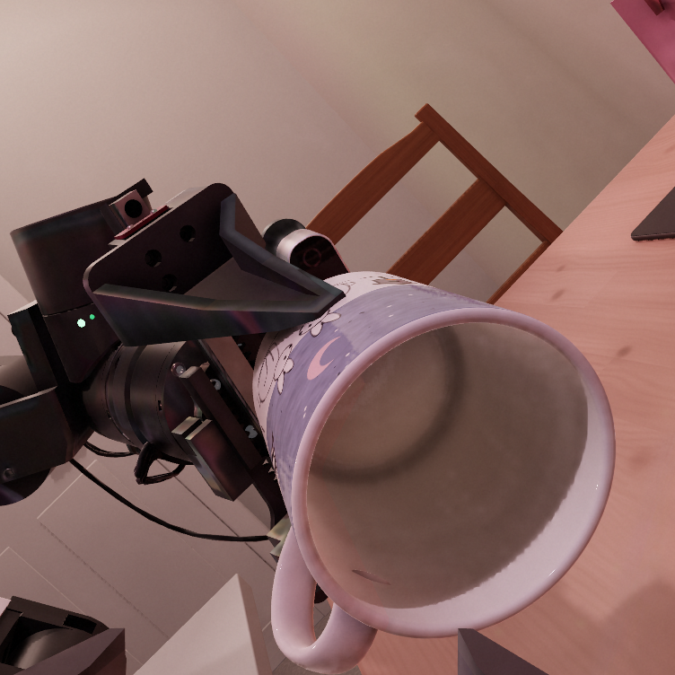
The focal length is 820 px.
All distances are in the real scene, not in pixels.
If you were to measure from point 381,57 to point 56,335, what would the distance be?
5.135 feet

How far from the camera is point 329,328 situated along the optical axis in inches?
8.02

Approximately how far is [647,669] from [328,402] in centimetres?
24.3

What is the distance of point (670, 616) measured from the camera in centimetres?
35.3

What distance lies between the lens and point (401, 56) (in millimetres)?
1690

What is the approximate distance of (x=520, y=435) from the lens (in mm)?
233

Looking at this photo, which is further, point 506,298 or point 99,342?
point 506,298

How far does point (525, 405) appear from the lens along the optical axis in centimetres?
23.0

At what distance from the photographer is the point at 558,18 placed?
1172 mm

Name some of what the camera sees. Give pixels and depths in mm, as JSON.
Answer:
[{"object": "coffee cup", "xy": [482, 471], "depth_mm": 243}, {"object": "chair", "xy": [478, 196], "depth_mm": 1300}]

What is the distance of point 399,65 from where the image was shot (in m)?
1.73

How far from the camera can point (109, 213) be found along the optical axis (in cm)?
27.3

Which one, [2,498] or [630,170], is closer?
[2,498]

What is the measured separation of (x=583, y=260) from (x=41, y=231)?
53.9 centimetres

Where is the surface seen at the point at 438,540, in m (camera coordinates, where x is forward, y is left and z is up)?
(0.231, -0.028, -0.056)

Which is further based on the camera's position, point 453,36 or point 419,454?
point 453,36

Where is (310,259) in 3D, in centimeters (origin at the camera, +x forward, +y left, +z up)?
(34.9, 1.2, 3.3)

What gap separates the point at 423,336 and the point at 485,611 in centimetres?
8.9
